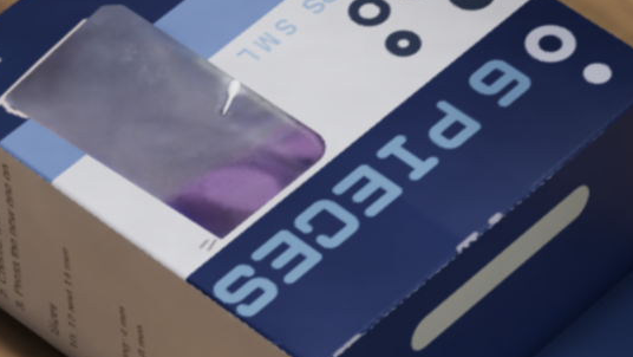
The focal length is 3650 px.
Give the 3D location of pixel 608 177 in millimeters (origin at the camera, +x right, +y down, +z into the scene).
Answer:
(44, 0, 546)

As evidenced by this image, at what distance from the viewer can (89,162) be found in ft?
1.75

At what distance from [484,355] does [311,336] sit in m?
0.04

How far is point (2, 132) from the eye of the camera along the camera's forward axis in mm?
539

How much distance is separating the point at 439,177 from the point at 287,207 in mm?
23

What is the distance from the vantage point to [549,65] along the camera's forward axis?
54.5cm

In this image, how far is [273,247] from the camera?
0.52 metres

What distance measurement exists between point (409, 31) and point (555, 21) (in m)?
0.02

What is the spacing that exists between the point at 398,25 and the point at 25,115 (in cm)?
5.8

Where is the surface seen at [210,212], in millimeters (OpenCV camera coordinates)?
(-15, 5, 528)

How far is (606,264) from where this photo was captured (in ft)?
1.84

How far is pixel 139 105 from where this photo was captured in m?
0.54

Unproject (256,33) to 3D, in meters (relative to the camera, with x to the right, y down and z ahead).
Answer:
(-0.009, -0.022, 0.551)

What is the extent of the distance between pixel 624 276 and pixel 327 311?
2.73 inches

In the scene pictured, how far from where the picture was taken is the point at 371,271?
52.0 cm

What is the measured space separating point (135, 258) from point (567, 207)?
0.07m

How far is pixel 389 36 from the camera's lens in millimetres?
550

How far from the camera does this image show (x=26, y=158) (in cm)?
53.5
